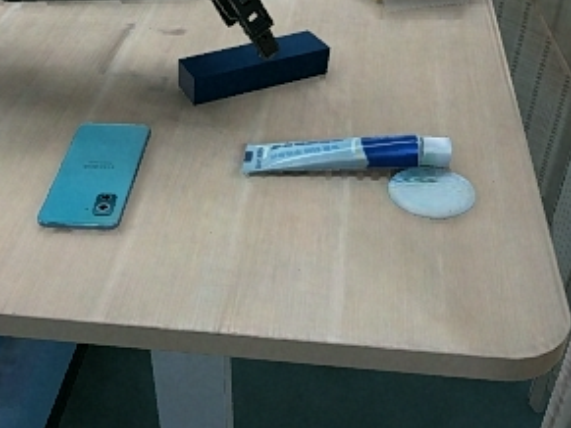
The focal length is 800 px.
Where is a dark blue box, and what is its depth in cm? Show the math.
Location: (222, 67)
Edge pixels: (178, 84), (329, 48)
Span in pixels = √((329 − 178)² + (84 − 48)²) = 155 px
Actual span ≈ 17.1 cm
Distance from the camera = focal length × actual span / span in pixels = 800 × 17.1 / 155 = 88.3 cm
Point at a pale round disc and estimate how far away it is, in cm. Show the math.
Location: (415, 189)
Edge pixels: (388, 192), (474, 192)
Span in pixels = 474 − 388 = 86 px
Actual span ≈ 7.7 cm
Distance from the camera = focal length × actual span / span in pixels = 800 × 7.7 / 86 = 71.6 cm
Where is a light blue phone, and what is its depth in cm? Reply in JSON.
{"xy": [110, 179], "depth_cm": 72.9}
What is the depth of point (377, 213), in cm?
70.0
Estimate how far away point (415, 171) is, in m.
0.745
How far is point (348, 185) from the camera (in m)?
0.733
